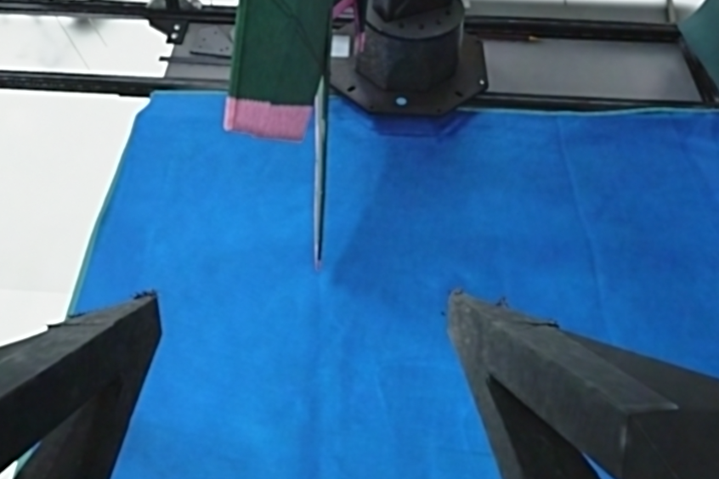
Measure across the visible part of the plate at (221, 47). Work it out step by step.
Actual span ≈ 5.1 cm
Edges: (195, 38), (231, 42)
Span in the image = √((231 - 195)² + (42 - 38)²) = 36 px
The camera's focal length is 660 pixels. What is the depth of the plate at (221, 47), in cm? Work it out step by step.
Distance from the camera = focal length × actual span / span in the image = 660 × 5.1 / 36 = 93.5 cm
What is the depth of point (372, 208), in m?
0.740
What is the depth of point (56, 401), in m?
0.105
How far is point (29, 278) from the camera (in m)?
1.578
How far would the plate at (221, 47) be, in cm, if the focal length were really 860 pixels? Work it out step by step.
Distance from the camera = focal length × actual span / span in the image = 860 × 5.1 / 36 = 121.8 cm
